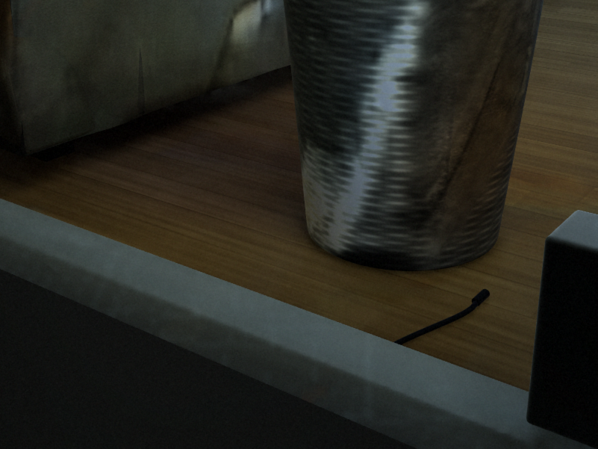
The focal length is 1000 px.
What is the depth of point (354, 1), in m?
0.918
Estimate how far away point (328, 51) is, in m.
0.959
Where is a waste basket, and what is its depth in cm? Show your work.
Position in the image: (459, 49)
Endpoints: (293, 93), (526, 93)
Size in the image = 526 - 293 = 233 px
Real size ~ 23.2 cm
Depth = focal length * real size / size in the image = 1000 * 23.2 / 233 = 99.6 cm
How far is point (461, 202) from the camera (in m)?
0.999
